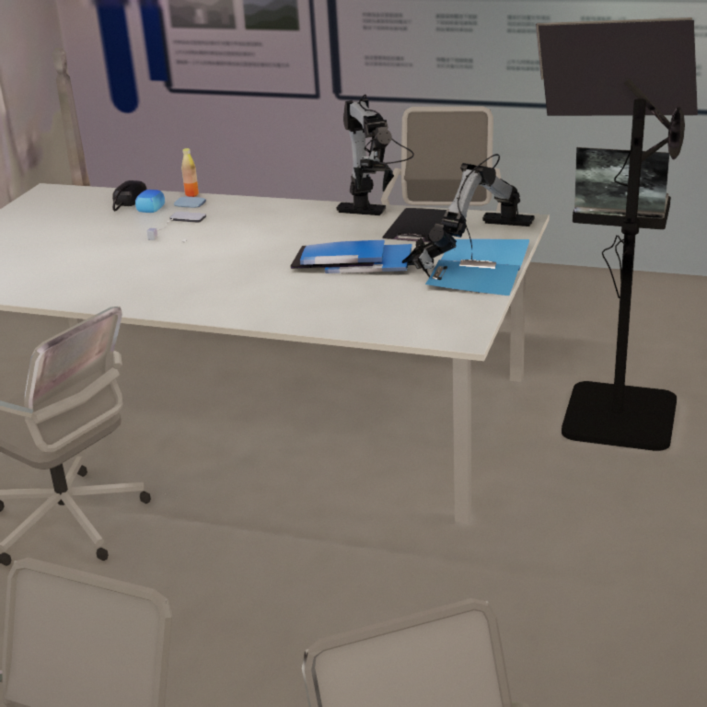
<question>How far is the blue folder at pixel (360, 252) to the spot at pixel (174, 308)?</question>
<answer>They're about 0.73 metres apart.</answer>
<question>How far does the camera sit from the spot at pixel (79, 523)?</question>
<answer>Around 4.06 metres.</answer>
<question>What's the z-distance of the spot at pixel (587, 202) from the camera?</question>
<answer>4.31 metres from the camera.</answer>
<question>Estimate, in the real 3D scene, the distance from the spot at pixel (257, 237) to the screen stand at pixel (646, 81).</question>
<answer>Straight line: 1.60 metres.</answer>
<question>Depth reading at the spot at pixel (174, 308)?</question>
<answer>Approximately 4.09 metres.</answer>
<question>Is the separation between the screen stand at pixel (646, 81) and the camera under 10 metres?</question>
<answer>Yes</answer>
